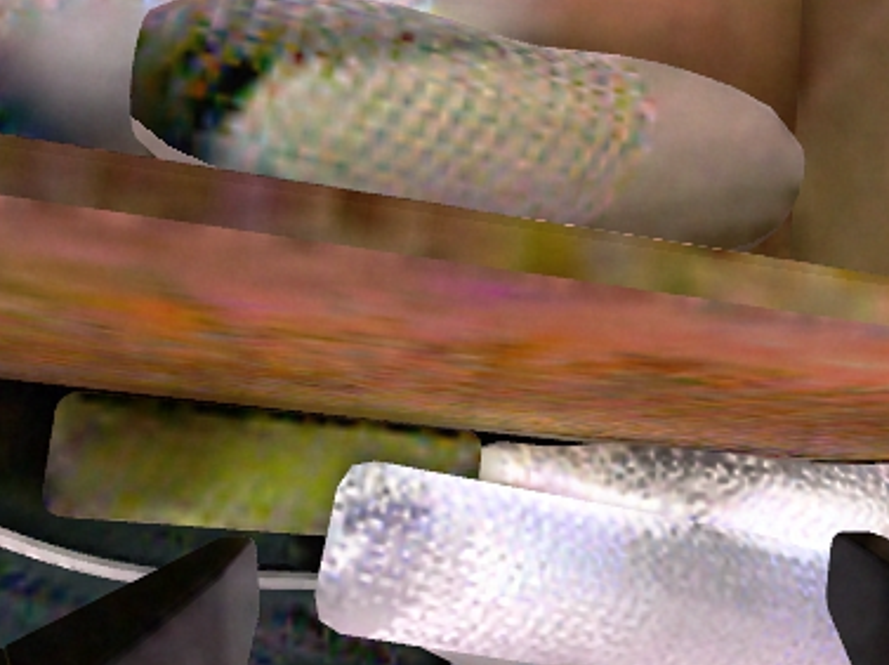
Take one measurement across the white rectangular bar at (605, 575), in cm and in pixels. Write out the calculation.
Real size: about 2.4 cm
Edge pixels: (591, 664), (616, 507)
Size in pixels = sqrt((616 - 591)^2 + (664 - 507)^2) = 159 px
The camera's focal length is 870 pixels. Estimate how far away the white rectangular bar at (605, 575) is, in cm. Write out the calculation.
Depth = focal length * real size / size in pixels = 870 * 2.4 / 159 = 13.1 cm
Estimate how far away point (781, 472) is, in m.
0.149
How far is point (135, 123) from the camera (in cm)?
12.0
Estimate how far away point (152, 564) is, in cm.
14.0
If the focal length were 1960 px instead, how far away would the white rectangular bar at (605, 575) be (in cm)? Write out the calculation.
Depth = focal length * real size / size in pixels = 1960 * 2.4 / 159 = 29.6 cm
